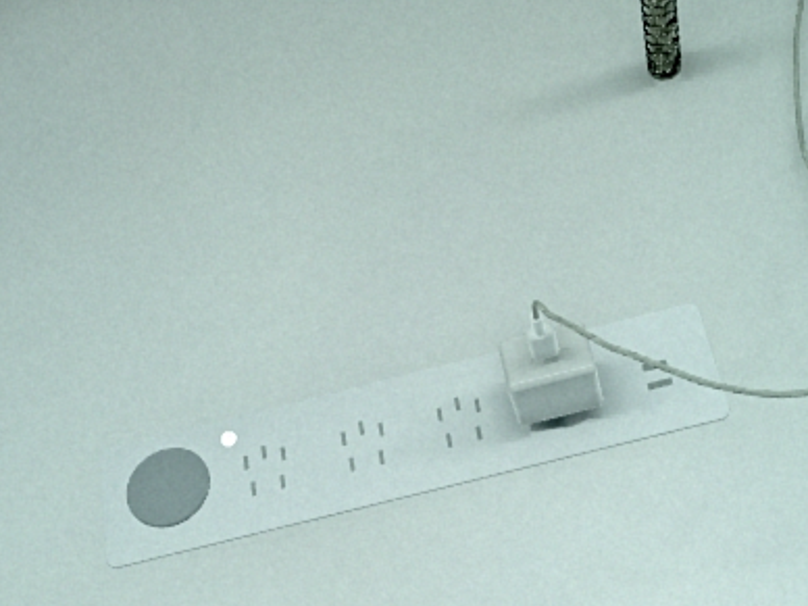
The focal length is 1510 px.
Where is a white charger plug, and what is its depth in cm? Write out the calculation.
Pixel: (538, 373)
Opposite edges: (504, 375), (591, 353)
Apparent span = √((591 − 504)² + (375 − 353)²) = 90 px
True span ≈ 3.5 cm
Distance from the camera = focal length × true span / apparent span = 1510 × 3.5 / 90 = 58.7 cm
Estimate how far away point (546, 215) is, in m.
0.675
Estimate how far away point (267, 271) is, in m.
0.688
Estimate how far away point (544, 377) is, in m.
0.596
